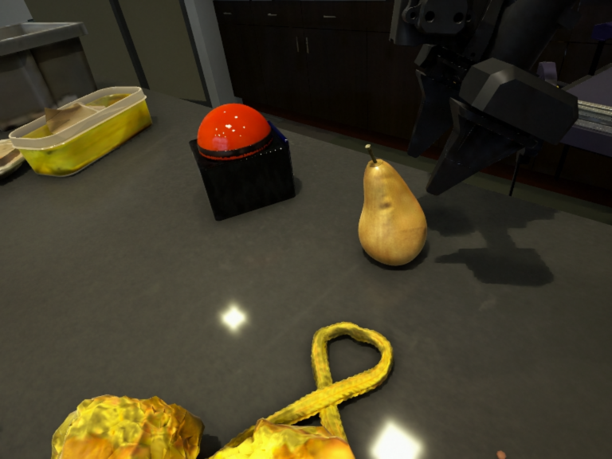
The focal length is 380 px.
> Not the length, the width: how wide is the push button?
4.4 inches
> Which one is more in the foreground, the push button or the yellow plastic container at x=112, y=132?
the push button
